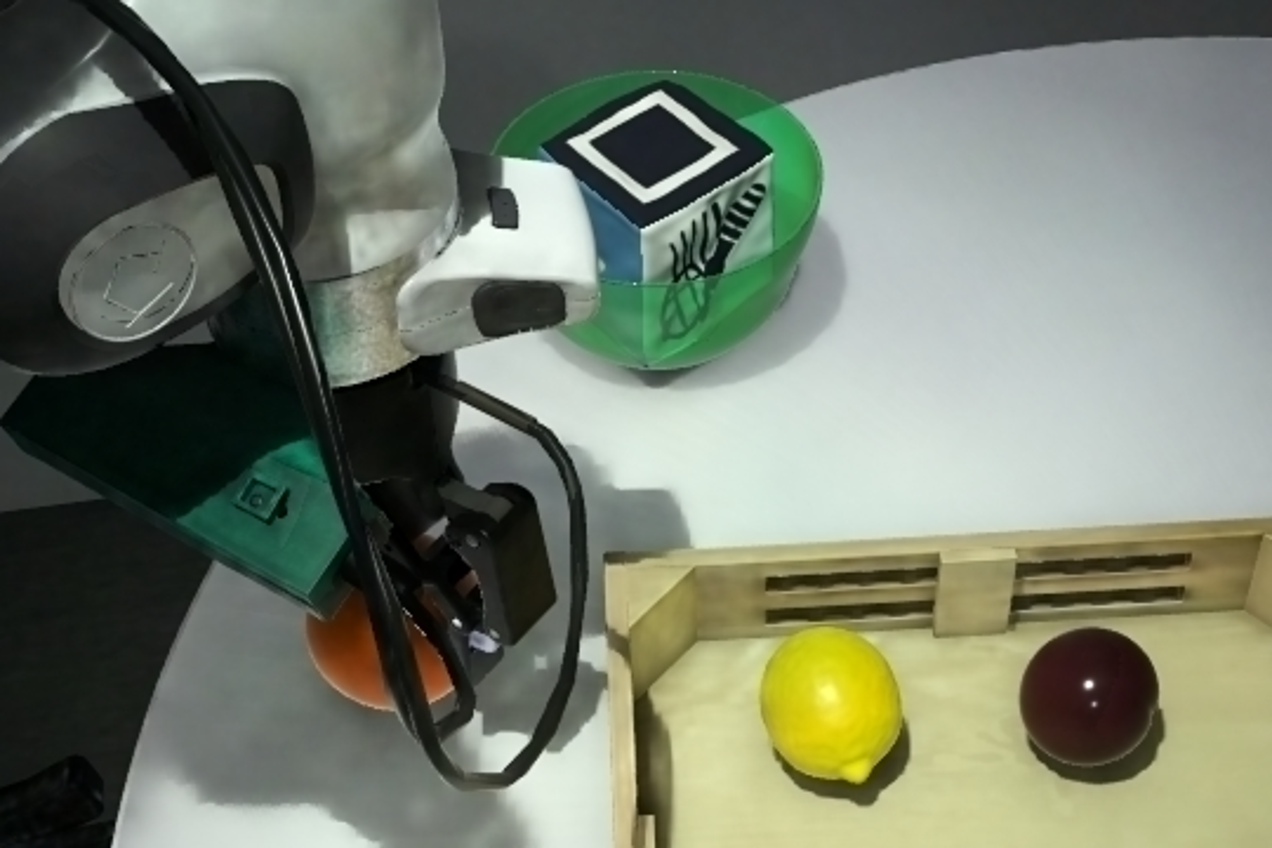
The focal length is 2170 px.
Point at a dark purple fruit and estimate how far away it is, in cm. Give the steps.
Location: (1082, 693)
Endpoints: (1018, 696), (1158, 696)
Size in pixels = 1158 - 1018 = 140 px
Physical size ≈ 5.3 cm
Distance from the camera = focal length × physical size / size in pixels = 2170 × 5.3 / 140 = 82.2 cm
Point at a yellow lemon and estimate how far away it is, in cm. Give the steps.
Location: (816, 726)
Endpoints: (777, 650), (883, 755)
Size in pixels = √((883 - 777)² + (755 - 650)²) = 149 px
Physical size ≈ 5.6 cm
Distance from the camera = focal length × physical size / size in pixels = 2170 × 5.6 / 149 = 81.6 cm
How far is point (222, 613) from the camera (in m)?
0.906
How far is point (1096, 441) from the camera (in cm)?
97.4
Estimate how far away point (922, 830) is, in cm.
82.5
